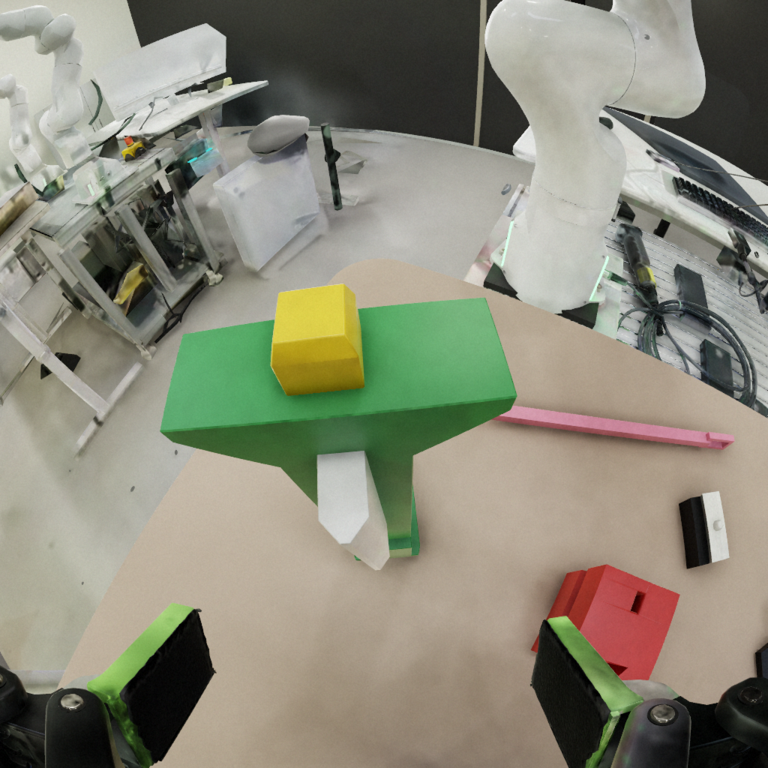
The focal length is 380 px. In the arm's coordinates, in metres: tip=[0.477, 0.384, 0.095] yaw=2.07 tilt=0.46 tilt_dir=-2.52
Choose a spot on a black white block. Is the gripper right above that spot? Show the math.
Black white block: pixel (698, 541)
Where the gripper would land: (391, 617)
Error right in the image ≈ 0.220 m
Error up in the image ≈ 0.018 m
Image right, in the arm's axes = (cos(yaw), sin(yaw)) = (cos(2.07), sin(2.07)) = (-0.479, 0.878)
Image up, in the arm's axes = (-sin(yaw), cos(yaw)) = (-0.878, -0.479)
Move = error right × image right + error up × image up = 0.220 × (-0.479, 0.878) + 0.018 × (-0.878, -0.479) = (-0.121, 0.185) m
Goal = tip + move = (0.477, 0.384) + (-0.121, 0.185) = (0.356, 0.569) m
Length of the move = √((-0.121)² + 0.185²) = 0.221 m
Lined up (within 0.02 m)? 0.221 ≥ 0.02, so no
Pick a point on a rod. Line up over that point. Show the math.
Rod: pixel (663, 435)
Where the gripper would land: (391, 617)
Error right in the image ≈ 0.214 m
Error up in the image ≈ 0.106 m
Image right, in the arm's axes = (cos(yaw), sin(yaw)) = (cos(2.07), sin(2.07)) = (-0.479, 0.878)
Image up, in the arm's axes = (-sin(yaw), cos(yaw)) = (-0.878, -0.479)
Move = error right × image right + error up × image up = 0.214 × (-0.479, 0.878) + 0.106 × (-0.878, -0.479) = (-0.196, 0.137) m
Goal = tip + move = (0.477, 0.384) + (-0.196, 0.137) = (0.281, 0.521) m
Length of the move = √((-0.196)² + 0.137²) = 0.239 m
Already lined up (within 0.02 m)? 0.239 ≥ 0.02, so no
